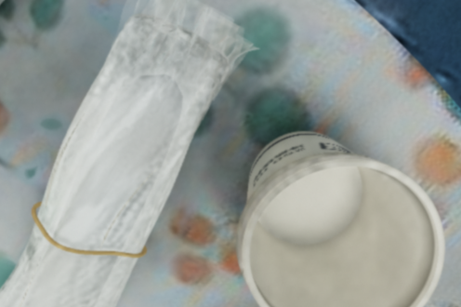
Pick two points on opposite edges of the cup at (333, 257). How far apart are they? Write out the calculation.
Actual span ≈ 7.3 cm
Edges: (260, 306), (428, 195)
Span in pixels = √((428 - 260)² + (306 - 195)²) = 201 px
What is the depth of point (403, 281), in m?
0.242
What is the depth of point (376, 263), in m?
0.265
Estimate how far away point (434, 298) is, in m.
0.336
